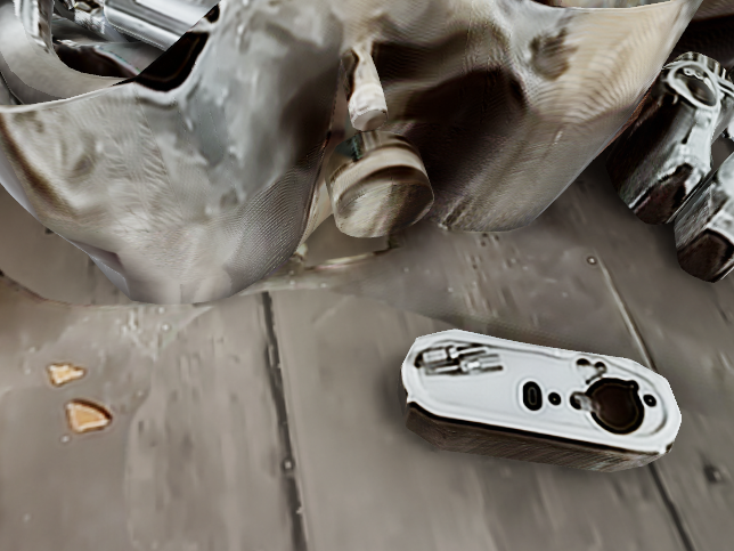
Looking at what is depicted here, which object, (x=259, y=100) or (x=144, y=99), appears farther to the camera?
(x=259, y=100)

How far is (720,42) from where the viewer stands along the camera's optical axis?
394mm

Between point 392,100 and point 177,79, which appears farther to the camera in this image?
point 392,100

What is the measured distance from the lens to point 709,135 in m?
0.336

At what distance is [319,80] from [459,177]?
96mm

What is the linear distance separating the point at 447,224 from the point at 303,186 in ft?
0.357

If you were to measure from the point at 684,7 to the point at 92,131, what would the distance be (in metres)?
0.235

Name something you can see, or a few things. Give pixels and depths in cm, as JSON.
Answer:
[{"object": "silver curved metal block", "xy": [715, 231], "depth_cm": 32.5}, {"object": "grey oval cover", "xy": [555, 386], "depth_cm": 27.8}]

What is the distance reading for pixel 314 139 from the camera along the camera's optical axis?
0.880 ft

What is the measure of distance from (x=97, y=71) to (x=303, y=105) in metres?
0.117

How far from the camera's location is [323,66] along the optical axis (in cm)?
25.4

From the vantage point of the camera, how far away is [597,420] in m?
0.270

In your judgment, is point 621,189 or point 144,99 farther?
point 621,189

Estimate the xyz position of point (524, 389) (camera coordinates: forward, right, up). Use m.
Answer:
(0.276, 0.074, -0.054)

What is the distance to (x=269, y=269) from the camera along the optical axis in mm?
333

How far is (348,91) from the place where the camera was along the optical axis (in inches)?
9.79

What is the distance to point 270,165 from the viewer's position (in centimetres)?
25.4

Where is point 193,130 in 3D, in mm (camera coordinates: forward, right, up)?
(224, -67, 55)
